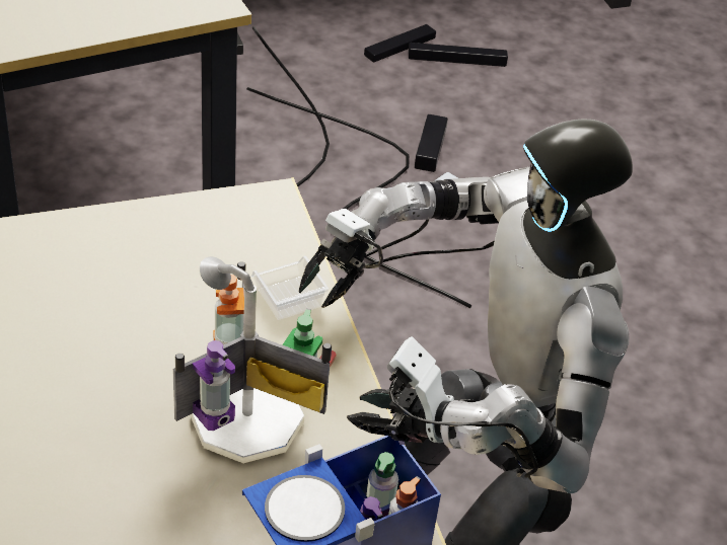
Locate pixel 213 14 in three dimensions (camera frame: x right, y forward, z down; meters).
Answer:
(-0.308, 2.814, -0.530)

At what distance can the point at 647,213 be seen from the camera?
3687mm

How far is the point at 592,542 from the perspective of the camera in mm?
2878

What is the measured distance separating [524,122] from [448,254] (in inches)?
25.15

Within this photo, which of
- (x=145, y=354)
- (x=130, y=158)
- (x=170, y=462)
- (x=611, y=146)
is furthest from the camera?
(x=130, y=158)

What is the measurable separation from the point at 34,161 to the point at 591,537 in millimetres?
1779

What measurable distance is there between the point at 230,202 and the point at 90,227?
0.804 ft

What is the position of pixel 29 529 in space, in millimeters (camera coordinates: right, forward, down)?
(-454, 1863, 350)

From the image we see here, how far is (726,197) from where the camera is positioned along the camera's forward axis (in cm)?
376.3

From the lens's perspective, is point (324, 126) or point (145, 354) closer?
point (145, 354)

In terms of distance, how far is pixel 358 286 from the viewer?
339.5 centimetres

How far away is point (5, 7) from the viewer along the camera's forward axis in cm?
277.6

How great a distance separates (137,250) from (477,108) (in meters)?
1.888

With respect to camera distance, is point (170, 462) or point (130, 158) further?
point (130, 158)

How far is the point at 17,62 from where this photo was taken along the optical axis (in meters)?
2.652

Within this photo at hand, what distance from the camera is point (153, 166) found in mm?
3674

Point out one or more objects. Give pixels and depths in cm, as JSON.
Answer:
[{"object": "round disc", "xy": [314, 496], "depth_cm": 178.0}, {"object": "pump bottle", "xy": [220, 387], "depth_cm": 186.1}]

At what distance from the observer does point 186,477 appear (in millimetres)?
1946
